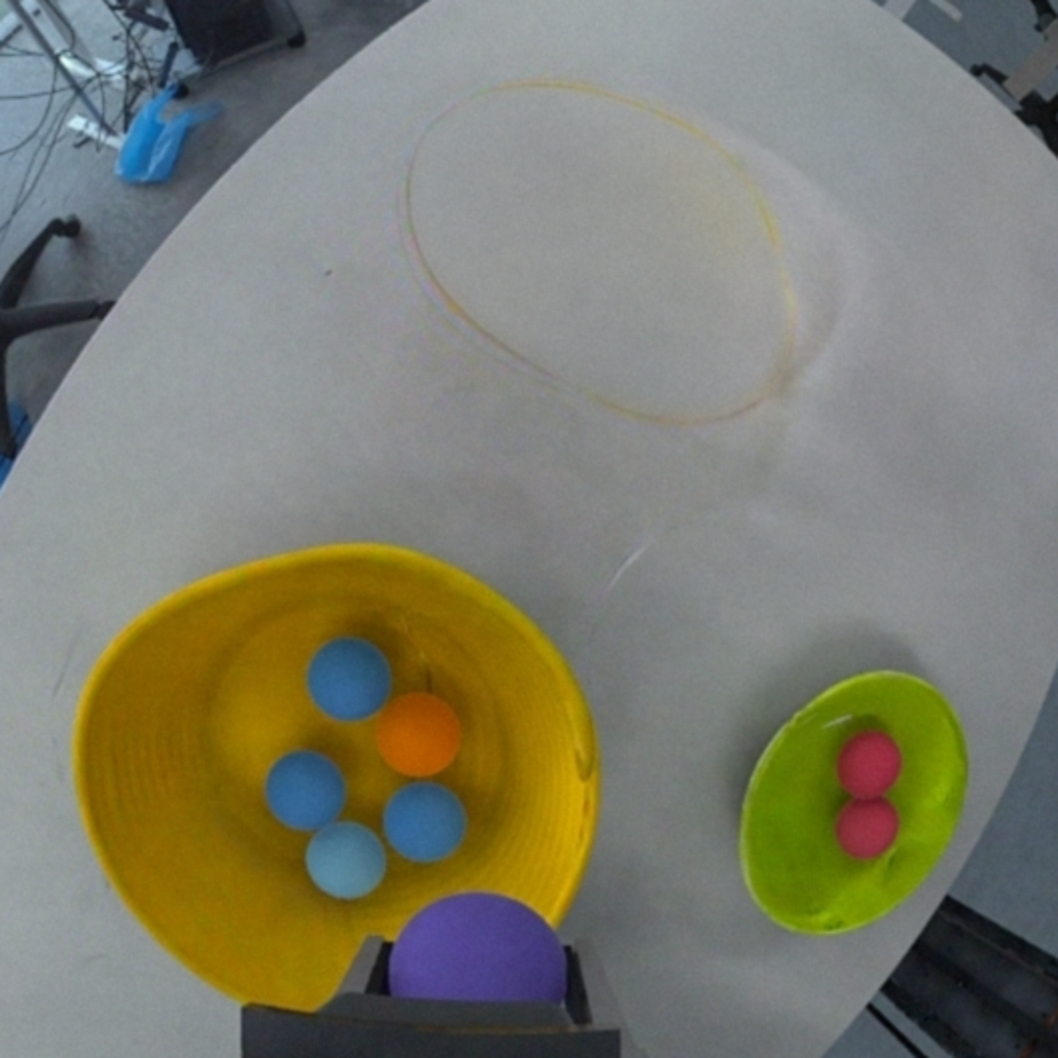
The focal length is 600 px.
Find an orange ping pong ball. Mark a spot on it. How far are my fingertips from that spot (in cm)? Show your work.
Where the fingertips would meet: at (478, 964), depth ≈ 11.6 cm
Orange ping pong ball: at (408, 729), depth ≈ 25.0 cm
Ahead = object depth - fingertip depth = 25.0 - 11.6 = 13.4 cm
Right of the fingertips ≈ -3.5 cm
Down from the fingertips ≈ -1.7 cm
Distance = sqrt(ahead^2 + right^2 + down^2) = sqrt(13.4^2 + (-3.5)^2 + (-1.7)^2) = 14.0 cm
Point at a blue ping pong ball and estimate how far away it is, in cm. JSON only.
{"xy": [414, 816], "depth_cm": 24.8}
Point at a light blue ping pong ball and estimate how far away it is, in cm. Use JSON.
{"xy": [350, 852], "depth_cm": 24.7}
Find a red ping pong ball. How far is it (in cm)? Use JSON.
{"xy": [880, 771], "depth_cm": 26.1}
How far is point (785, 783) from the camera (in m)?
0.297
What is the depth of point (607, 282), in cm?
32.1
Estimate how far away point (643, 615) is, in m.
0.306
